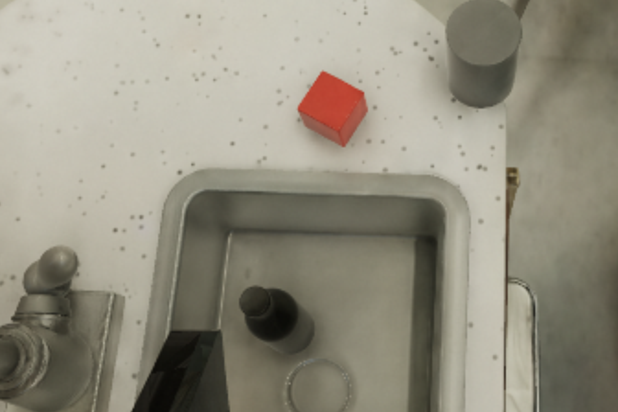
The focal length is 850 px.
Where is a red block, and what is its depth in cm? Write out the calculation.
Position in the image: (319, 113)
Edges: (307, 93), (360, 124)
Size in the image = √((360 − 307)² + (124 − 93)²) = 61 px
Physical size ≈ 3.9 cm
Depth = focal length × physical size ÷ size in the image = 850 × 3.9 ÷ 61 = 54.3 cm
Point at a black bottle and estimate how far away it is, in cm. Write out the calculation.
Position in the image: (286, 335)
Edges: (257, 338), (293, 298)
Size in the image = √((293 − 257)² + (338 − 298)²) = 54 px
Physical size ≈ 3.1 cm
Depth = focal length × physical size ÷ size in the image = 850 × 3.1 ÷ 54 = 48.8 cm
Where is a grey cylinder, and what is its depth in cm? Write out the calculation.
Position in the image: (493, 37)
Edges: (447, 53), (518, 53)
Size in the image = 518 − 447 = 71 px
Physical size ≈ 4.0 cm
Depth = focal length × physical size ÷ size in the image = 850 × 4.0 ÷ 71 = 47.9 cm
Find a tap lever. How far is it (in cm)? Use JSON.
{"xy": [48, 278], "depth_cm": 42.0}
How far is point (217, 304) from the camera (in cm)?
56.2
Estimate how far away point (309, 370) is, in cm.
54.9
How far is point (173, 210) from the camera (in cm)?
51.3
